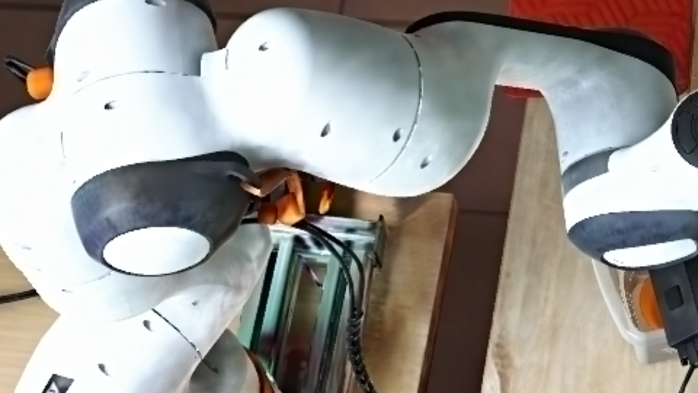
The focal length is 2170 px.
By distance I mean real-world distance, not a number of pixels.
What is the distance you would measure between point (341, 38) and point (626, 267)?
347 mm

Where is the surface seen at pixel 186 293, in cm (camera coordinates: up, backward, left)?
(-7.3, -165.6, 12.3)

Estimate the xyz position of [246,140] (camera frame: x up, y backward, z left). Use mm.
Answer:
(36, -1406, 66)

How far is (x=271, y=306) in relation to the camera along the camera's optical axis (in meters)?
2.096

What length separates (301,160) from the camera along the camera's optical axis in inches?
56.22

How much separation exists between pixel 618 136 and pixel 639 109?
1.07 inches

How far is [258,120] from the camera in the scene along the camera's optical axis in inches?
55.09

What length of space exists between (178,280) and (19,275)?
62.2 cm

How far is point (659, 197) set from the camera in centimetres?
157.1

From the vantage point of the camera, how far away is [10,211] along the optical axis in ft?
4.839

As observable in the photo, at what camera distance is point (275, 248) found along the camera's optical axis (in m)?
2.125

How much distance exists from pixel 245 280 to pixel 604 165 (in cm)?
31.4

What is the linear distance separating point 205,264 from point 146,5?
0.295m

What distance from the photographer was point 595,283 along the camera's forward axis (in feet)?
6.693

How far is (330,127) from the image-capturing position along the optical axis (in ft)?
4.618

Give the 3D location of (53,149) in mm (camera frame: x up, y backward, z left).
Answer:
(31, -1464, 197)

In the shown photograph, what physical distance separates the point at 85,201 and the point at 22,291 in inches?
33.02

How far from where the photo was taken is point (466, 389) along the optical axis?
298.7 cm
